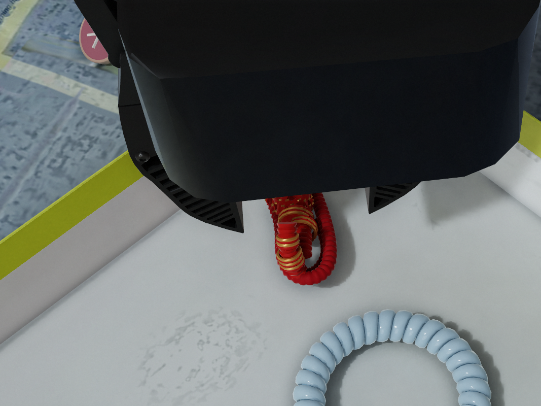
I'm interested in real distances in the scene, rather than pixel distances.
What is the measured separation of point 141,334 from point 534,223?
0.421ft

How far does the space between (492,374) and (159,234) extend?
11.5 centimetres

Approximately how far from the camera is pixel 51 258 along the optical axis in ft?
1.200

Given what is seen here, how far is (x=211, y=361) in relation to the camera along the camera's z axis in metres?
0.359

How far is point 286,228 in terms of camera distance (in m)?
0.352

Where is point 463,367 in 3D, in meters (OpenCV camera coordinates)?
(0.055, 0.047, 0.340)

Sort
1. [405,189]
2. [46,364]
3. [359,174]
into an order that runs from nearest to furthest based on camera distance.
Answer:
[359,174]
[405,189]
[46,364]

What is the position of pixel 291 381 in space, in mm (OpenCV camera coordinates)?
(6, 53, 354)

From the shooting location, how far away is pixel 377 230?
15.06 inches

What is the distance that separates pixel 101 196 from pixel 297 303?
6.8 centimetres

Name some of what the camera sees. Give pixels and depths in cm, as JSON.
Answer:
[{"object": "red braided bracelet", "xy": [288, 232], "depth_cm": 35.2}, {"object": "blue spiral hair tie", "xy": [386, 325], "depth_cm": 35.0}]

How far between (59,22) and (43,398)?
0.509 ft

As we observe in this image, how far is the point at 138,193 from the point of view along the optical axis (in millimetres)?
377

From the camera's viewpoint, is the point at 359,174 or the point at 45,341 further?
the point at 45,341

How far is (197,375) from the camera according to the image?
14.06 inches

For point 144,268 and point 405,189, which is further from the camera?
point 144,268

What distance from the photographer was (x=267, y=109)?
136mm

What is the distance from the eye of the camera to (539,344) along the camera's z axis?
1.163ft
